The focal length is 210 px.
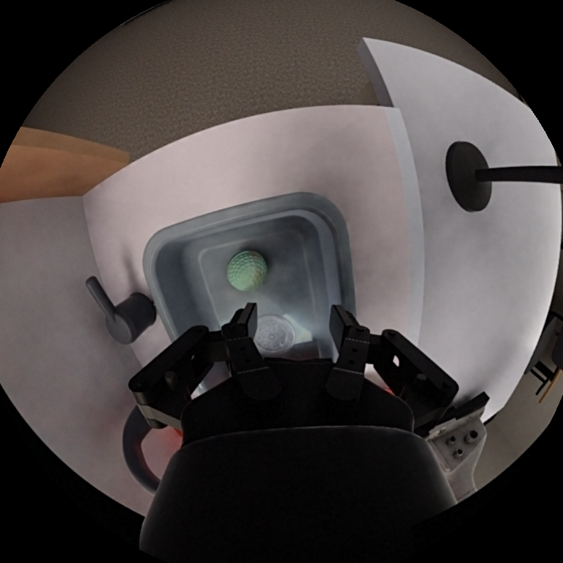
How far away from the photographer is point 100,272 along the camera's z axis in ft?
0.540

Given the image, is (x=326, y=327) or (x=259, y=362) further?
(x=326, y=327)

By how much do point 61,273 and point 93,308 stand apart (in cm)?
5.1

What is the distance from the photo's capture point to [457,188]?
0.136m

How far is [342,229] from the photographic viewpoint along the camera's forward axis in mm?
152

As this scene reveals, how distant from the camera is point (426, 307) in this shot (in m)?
0.184

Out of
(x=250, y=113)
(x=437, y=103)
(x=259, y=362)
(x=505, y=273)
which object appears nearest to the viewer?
(x=259, y=362)

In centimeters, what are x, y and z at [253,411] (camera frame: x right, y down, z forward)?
(-0.9, 4.1, 5.7)

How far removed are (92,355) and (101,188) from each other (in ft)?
0.533

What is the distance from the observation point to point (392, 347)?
0.311 ft

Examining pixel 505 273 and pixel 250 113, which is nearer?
pixel 505 273

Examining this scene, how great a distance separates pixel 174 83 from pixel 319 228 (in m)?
1.193

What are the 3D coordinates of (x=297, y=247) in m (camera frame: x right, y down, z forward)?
(0.018, -0.036, 0.220)

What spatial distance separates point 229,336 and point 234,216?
0.090 metres

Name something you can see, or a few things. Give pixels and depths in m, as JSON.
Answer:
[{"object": "green ball", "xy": [248, 267], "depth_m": 0.188}, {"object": "faucet handle", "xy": [124, 330], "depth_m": 0.137}]

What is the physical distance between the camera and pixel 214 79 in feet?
2.060

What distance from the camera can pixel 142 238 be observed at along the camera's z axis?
0.156 metres

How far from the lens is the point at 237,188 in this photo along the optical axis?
0.478 ft
